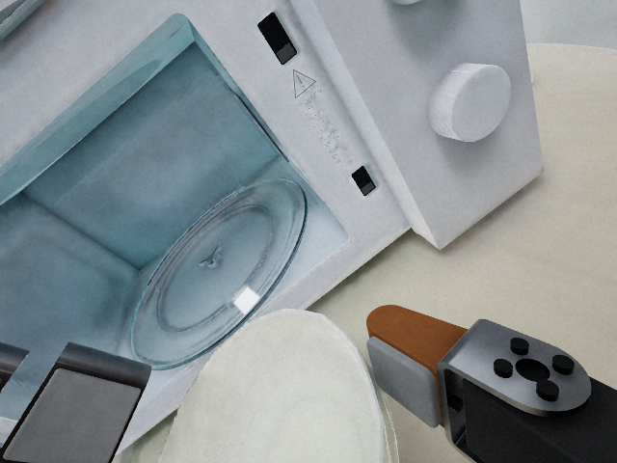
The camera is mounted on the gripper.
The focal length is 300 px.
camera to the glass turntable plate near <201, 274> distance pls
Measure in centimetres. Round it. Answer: The glass turntable plate near <201, 274> has a depth from the camera of 32 cm.
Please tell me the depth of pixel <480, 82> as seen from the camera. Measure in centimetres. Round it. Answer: Measured from the camera, pixel <480, 82> is 15 cm away.
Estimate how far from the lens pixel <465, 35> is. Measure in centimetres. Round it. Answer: The distance between the camera and pixel <465, 35> comes out to 15 cm.
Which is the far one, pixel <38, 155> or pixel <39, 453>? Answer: Checking pixel <38, 155> against pixel <39, 453>, the farther from the camera turns out to be pixel <38, 155>.
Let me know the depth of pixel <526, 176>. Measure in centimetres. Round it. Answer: Pixel <526, 176> appears at a camera distance of 22 cm.
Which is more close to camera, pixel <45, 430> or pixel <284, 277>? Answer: Between pixel <45, 430> and pixel <284, 277>, the one more in the foreground is pixel <45, 430>.
